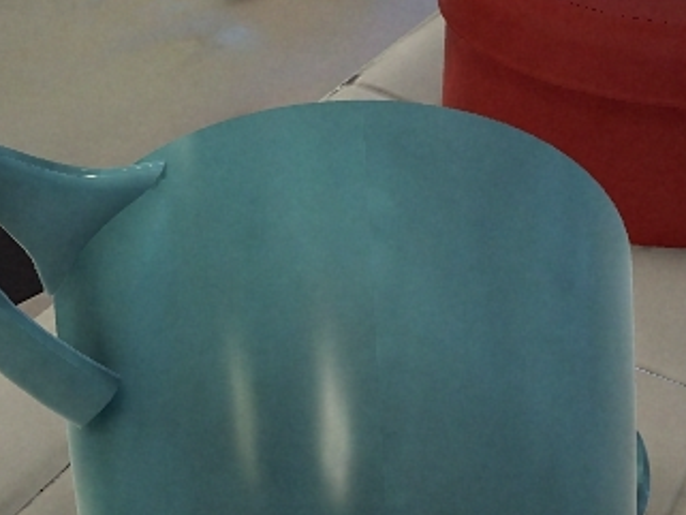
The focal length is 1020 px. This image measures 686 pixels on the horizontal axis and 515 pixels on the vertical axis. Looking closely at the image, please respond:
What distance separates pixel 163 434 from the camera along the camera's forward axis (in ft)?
0.405

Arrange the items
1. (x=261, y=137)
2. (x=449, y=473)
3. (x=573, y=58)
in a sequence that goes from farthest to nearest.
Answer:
(x=573, y=58), (x=261, y=137), (x=449, y=473)

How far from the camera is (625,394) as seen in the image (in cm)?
14.2

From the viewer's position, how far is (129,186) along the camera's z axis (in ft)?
0.460

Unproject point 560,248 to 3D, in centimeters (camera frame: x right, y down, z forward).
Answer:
(2.9, -0.1, 13.9)

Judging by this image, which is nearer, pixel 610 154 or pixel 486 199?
pixel 486 199

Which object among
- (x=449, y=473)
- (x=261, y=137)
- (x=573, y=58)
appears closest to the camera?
(x=449, y=473)

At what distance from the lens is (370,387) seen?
119 millimetres

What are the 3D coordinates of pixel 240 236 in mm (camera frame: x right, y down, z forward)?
(-13, -3, 130)

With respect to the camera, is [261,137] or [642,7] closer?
[261,137]

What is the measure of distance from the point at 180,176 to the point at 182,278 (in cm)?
1.6

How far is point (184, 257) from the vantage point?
13.2cm

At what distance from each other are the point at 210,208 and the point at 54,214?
26mm

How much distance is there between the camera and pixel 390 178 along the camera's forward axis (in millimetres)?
132

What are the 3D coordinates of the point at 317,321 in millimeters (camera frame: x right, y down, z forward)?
(-3, 8, 122)

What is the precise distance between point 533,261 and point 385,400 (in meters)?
0.030

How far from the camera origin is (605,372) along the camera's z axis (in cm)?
13.7

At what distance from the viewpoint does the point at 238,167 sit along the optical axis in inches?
5.31

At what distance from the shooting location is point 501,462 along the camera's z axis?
4.67 inches

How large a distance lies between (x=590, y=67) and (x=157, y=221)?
14.5cm

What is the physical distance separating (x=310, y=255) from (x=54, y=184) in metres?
0.040

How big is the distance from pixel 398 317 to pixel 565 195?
3.6cm
